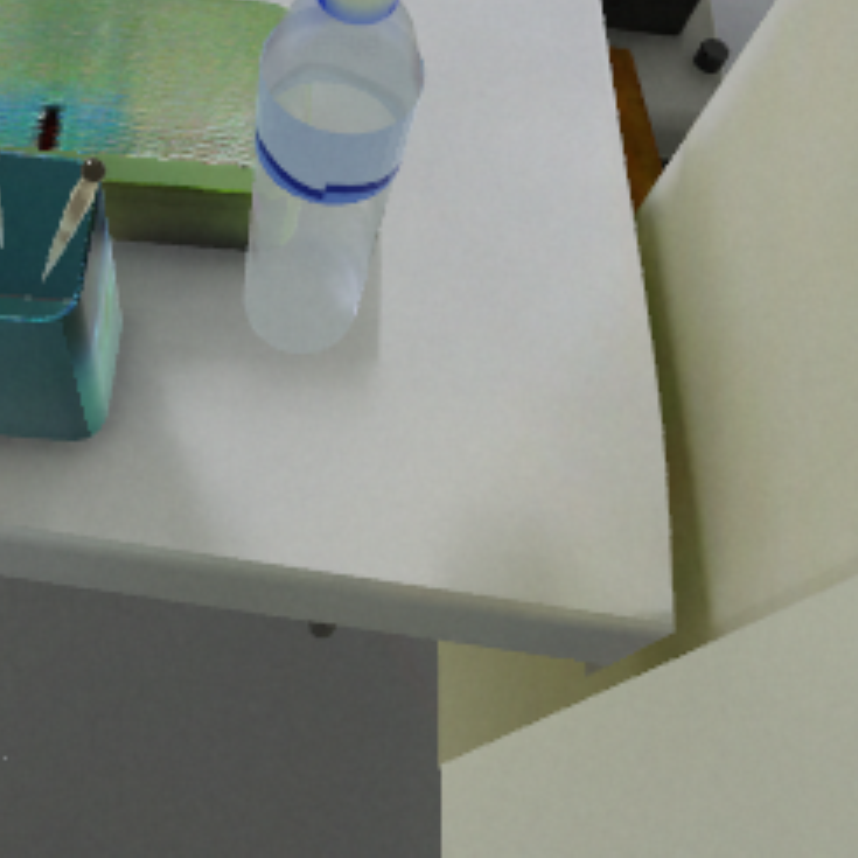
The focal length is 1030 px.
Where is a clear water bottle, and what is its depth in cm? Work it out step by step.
Pixel: (341, 152)
Edge pixels: (256, 132), (405, 144)
Size in pixels = √((405 − 256)² + (144 − 132)²) = 149 px
Actual size ≈ 5.9 cm
Distance from the camera = focal length × actual size ÷ size in pixels = 1030 × 5.9 ÷ 149 = 40.8 cm
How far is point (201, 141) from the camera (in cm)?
50.7
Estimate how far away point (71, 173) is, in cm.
44.2
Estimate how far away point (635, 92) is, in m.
1.010
